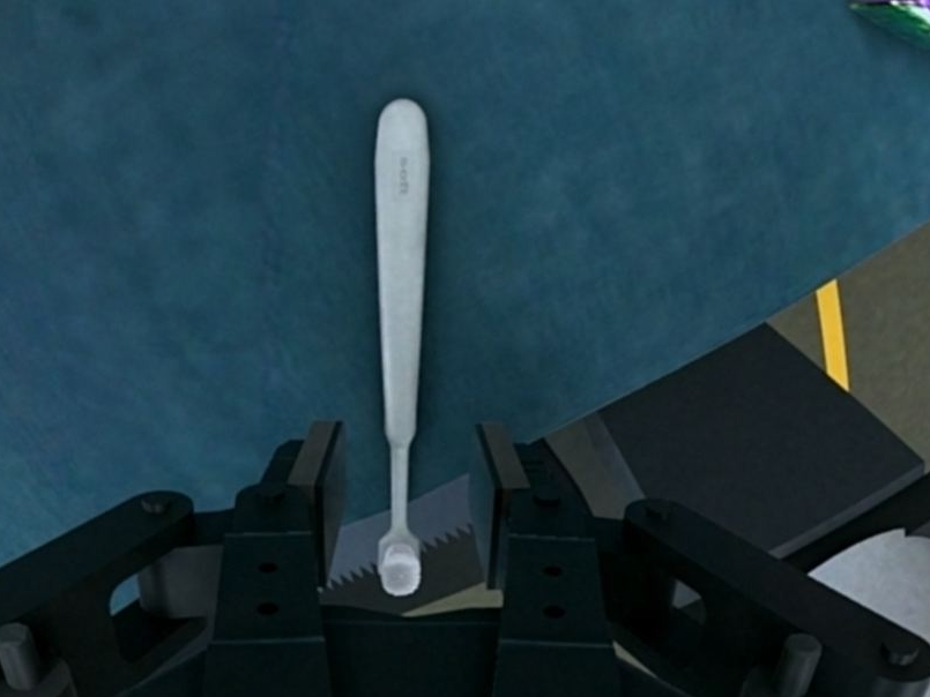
Query: Is 30 cm more than the distance from the fingertips to the white toothbrush located at (x=402, y=577)?
1: No 2: Yes
Result: 2
Query: Is the separation between the spot at pixel (x=156, y=61) and the tool tip below 20 cm?
1: Yes 2: No
Result: 1
Query: Is the spot at pixel (x=371, y=152) on the gripper's line, within 3 cm?
1: No 2: Yes
Result: 1
Query: Suppose you drive the end effector forward by 5.1 cm. Would you still come up short of the spot at pixel (x=371, y=152)?
1: Yes 2: No
Result: 1
